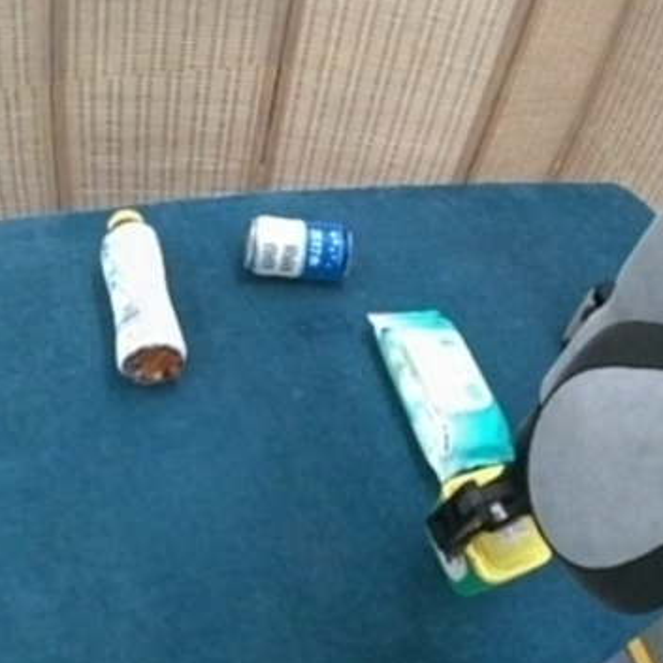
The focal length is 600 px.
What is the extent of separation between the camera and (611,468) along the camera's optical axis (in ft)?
0.525

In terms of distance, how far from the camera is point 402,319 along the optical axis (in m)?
0.674

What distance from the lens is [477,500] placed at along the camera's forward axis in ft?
1.162

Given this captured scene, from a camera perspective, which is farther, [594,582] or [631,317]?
[631,317]

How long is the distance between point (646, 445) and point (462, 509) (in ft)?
0.747

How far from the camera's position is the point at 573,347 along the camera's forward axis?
1.024ft

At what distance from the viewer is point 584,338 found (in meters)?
0.302

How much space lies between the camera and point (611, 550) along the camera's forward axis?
159 mm

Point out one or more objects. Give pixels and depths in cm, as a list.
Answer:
- white bottle [125,260]: 58.1 cm

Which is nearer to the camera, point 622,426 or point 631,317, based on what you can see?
point 622,426

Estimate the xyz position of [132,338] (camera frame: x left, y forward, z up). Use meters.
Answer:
(0.180, 0.520, -0.006)

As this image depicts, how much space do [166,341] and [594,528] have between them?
1.423 ft

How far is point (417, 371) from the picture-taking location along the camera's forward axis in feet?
1.938

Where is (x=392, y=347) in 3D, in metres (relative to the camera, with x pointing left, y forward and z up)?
(-0.064, 0.623, -0.017)

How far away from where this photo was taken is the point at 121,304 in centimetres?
55.5

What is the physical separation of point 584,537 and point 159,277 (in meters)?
0.506

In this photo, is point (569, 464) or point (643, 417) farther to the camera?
point (569, 464)

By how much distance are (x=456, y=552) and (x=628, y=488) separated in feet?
0.944
